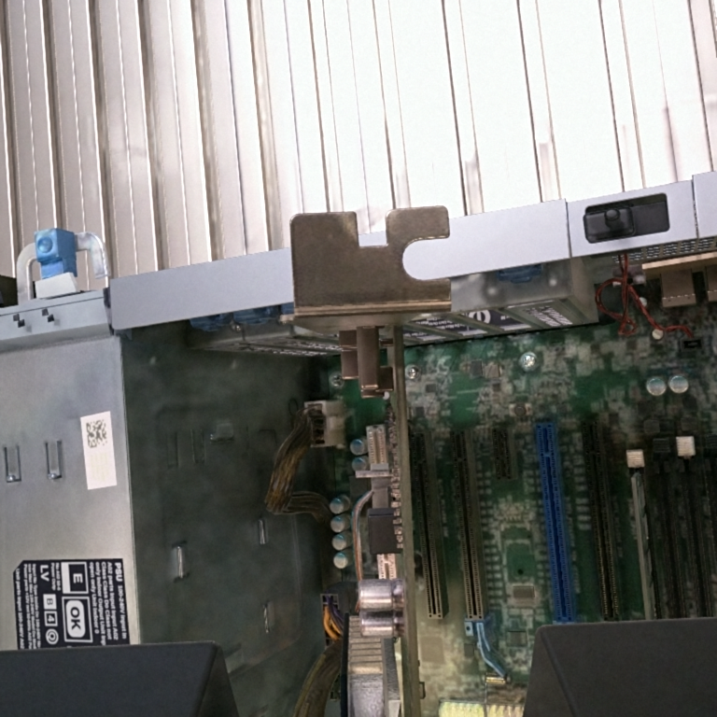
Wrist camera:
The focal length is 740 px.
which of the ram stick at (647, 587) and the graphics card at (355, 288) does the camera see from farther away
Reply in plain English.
Measured from the camera, the farther of the ram stick at (647, 587) and the graphics card at (355, 288) is the ram stick.
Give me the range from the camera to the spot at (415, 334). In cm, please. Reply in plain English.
Measured from the camera, the spot at (415, 334) is 38.1 cm away.
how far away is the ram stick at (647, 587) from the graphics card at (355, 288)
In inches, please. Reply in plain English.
Going straight from the graphics card at (355, 288) to the ram stick at (647, 587) covers 10.5 in.
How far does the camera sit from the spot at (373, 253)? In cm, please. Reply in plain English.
Looking through the camera, the spot at (373, 253) is about 9.0 cm away.
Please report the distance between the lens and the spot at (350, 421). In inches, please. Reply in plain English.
The spot at (350, 421) has a depth from the camera of 15.4 in.
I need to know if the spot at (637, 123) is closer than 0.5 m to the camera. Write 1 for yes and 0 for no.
1
